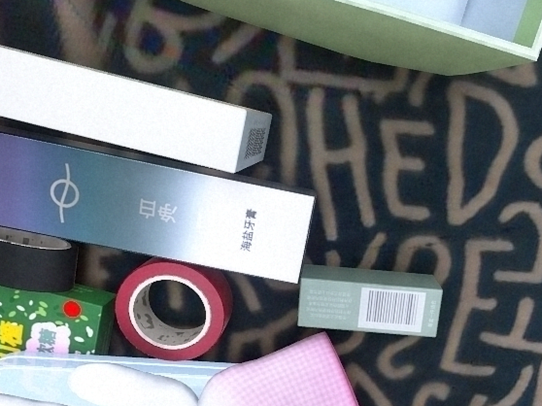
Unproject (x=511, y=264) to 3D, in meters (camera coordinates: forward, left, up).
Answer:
(0.221, -0.109, -0.028)

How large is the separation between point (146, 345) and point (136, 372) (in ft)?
0.074

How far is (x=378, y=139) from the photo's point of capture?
0.723ft

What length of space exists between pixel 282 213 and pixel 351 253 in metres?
0.041

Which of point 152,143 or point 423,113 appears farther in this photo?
point 423,113

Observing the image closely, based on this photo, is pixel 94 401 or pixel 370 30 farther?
pixel 94 401

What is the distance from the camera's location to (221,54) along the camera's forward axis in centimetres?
22.4

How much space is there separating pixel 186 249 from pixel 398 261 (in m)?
0.093

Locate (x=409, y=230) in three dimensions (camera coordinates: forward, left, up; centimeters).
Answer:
(22.4, -6.2, -1.3)

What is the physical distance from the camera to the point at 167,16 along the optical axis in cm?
22.5

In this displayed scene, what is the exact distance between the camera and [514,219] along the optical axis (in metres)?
0.218

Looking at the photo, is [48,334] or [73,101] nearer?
[73,101]

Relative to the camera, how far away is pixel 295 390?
0.212 metres

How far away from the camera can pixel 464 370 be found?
23.1cm

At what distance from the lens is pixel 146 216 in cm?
21.8

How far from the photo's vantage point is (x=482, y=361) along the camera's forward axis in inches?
9.01

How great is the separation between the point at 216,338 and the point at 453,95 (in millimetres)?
144
